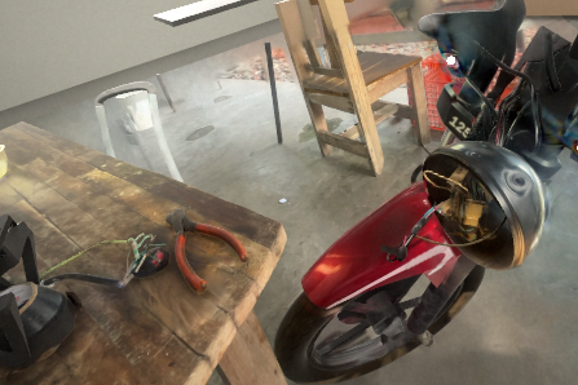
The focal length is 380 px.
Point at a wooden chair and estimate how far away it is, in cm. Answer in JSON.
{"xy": [343, 84], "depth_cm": 196.9}
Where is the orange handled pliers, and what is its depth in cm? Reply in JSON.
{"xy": [179, 221], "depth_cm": 50.9}
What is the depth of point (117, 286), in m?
0.417
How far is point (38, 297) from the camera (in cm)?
36.6
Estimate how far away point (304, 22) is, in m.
2.046
